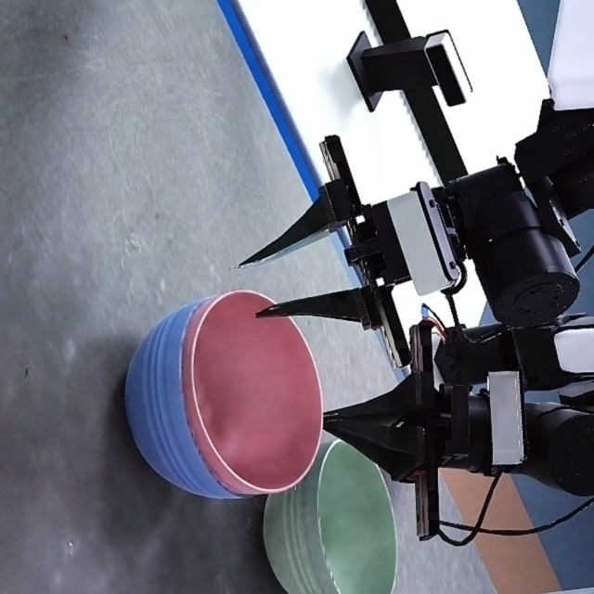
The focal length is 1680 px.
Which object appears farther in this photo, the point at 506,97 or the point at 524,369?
the point at 506,97

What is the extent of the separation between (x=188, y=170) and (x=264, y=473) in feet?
0.910

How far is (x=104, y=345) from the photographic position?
47.26 inches

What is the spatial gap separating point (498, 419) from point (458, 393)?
0.204 ft

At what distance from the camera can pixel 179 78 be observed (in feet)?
4.537

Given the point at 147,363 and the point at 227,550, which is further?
the point at 227,550

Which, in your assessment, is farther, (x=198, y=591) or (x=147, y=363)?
(x=198, y=591)

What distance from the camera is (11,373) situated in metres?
1.094

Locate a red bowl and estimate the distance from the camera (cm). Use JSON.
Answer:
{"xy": [228, 413], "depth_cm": 125.9}

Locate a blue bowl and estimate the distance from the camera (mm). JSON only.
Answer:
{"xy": [149, 376], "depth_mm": 1157}

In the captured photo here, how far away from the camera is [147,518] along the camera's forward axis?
3.957 feet

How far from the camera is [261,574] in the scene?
1341mm

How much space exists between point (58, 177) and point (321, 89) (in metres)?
0.499

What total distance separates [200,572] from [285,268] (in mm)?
334

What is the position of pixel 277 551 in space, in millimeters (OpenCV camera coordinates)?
(-15, 199, 1312)

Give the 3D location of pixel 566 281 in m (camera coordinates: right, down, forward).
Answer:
(0.181, -0.010, 1.127)

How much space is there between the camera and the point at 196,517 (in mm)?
1268

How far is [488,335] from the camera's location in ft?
3.989

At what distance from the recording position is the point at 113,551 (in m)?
1.159
